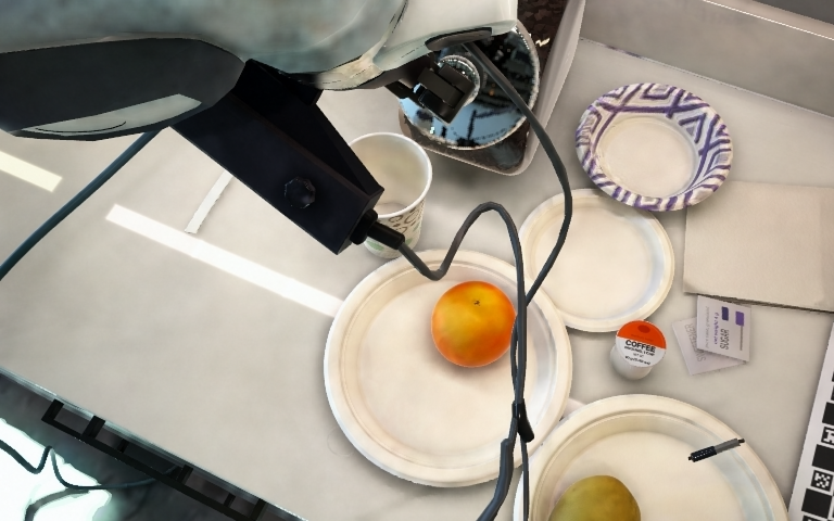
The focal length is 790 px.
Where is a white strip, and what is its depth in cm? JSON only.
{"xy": [223, 185], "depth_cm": 82.6}
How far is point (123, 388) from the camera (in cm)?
74.1
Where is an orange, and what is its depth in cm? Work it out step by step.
Position in the image: (463, 320)
Opposite edges: (473, 281), (473, 366)
Size in pixels = 366 - 281 = 85 px
Real size ≈ 7.6 cm
Depth = focal length * real size / size in pixels = 790 * 7.6 / 85 = 70.6 cm
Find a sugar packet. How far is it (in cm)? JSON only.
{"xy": [702, 359], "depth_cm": 71.9}
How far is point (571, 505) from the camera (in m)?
0.63
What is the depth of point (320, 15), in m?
0.27
